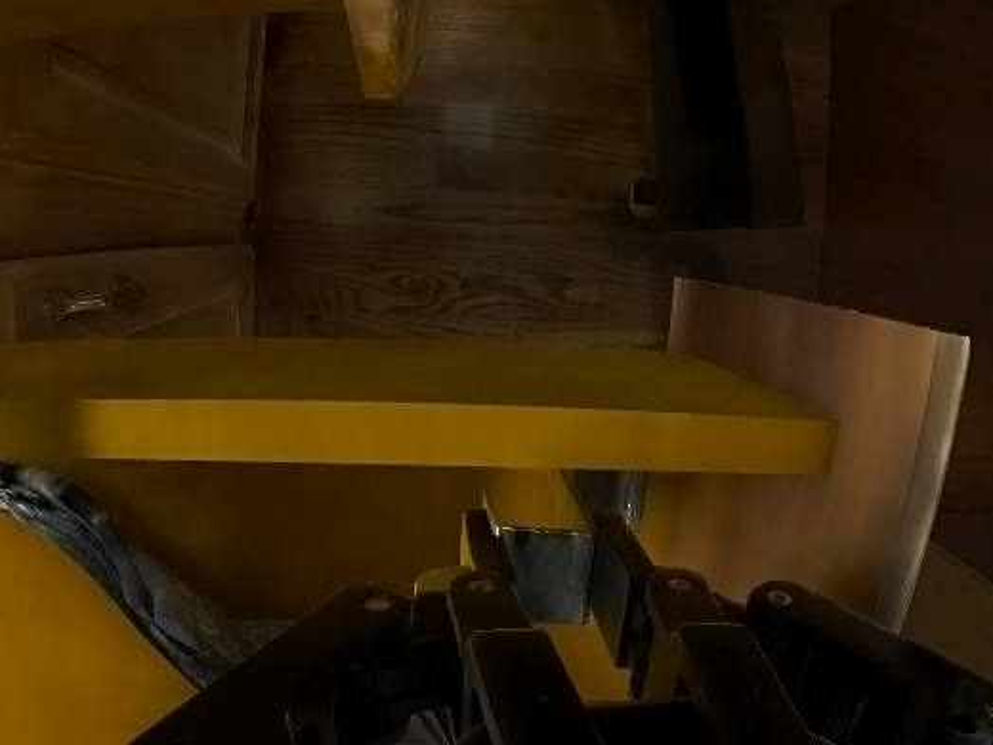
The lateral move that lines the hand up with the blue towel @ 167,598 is 4 inches left.
